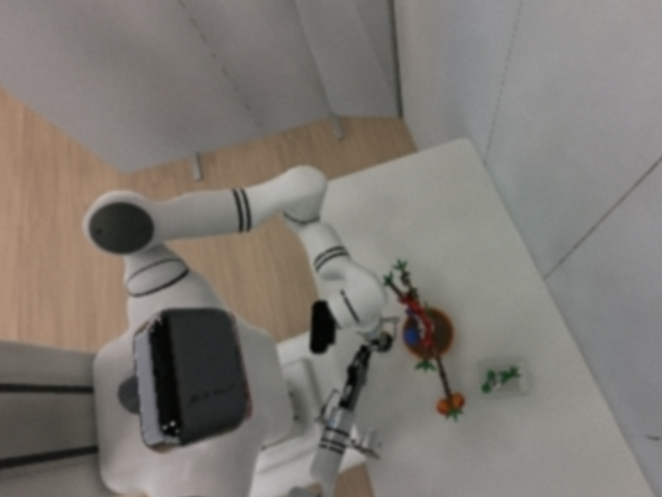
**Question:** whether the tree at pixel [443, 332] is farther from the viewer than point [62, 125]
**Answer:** nope

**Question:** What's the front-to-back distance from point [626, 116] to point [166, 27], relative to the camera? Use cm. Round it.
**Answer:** 118 cm

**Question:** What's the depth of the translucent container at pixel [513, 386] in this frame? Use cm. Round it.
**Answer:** 87 cm

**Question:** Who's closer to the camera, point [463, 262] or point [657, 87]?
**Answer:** point [657, 87]

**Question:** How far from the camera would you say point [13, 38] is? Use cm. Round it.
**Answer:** 165 cm

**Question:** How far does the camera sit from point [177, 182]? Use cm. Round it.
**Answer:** 231 cm

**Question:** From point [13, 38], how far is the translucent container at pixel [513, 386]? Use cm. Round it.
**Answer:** 204 cm

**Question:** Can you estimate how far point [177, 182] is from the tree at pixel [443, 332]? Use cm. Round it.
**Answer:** 184 cm

